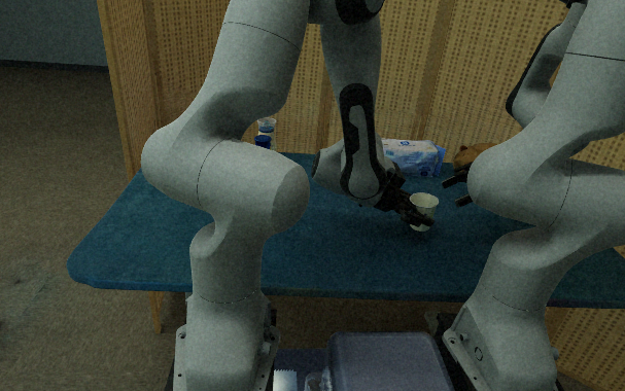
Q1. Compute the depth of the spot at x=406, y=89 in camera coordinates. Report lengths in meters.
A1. 1.914 m.

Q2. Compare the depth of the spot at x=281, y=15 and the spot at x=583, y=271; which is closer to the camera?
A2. The spot at x=281, y=15.

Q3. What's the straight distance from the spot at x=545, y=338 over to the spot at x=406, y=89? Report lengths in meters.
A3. 1.460 m.

